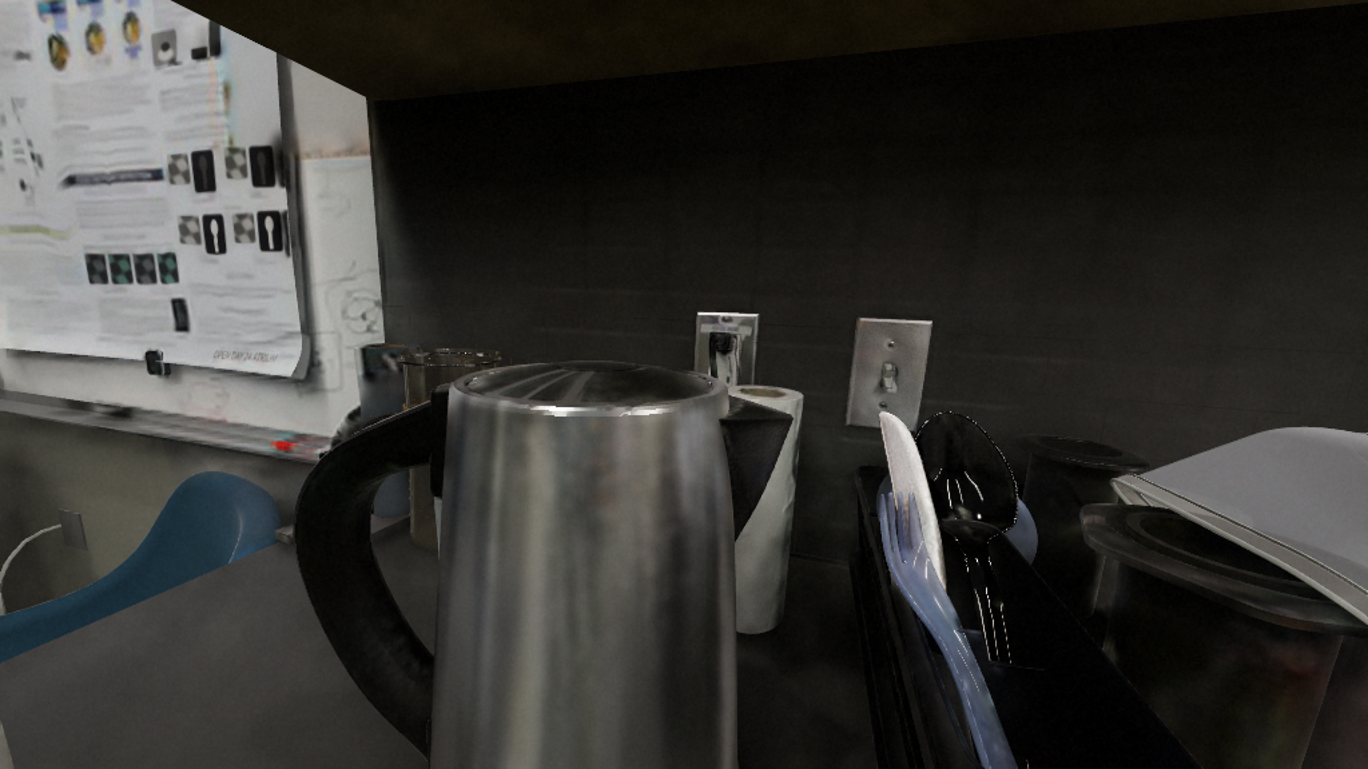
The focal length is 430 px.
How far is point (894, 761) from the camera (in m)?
0.254
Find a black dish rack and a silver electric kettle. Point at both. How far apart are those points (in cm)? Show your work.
Black dish rack: pixel (926, 741), depth: about 15.2 cm
Silver electric kettle: pixel (607, 644), depth: about 14.7 cm
Offset across the image: about 11.7 cm
Depth offset = 15.2 - 14.7 = 0.5 cm
Total distance = sqrt(offset across the image^2 + depth offset^2) = sqrt(11.7^2 + 0.5^2) = 11.7 cm
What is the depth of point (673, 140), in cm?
45.3
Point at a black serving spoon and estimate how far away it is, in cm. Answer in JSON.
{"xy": [958, 445], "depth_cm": 26.1}
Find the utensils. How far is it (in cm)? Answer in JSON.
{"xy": [922, 590], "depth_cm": 18.8}
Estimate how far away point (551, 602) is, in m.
0.143
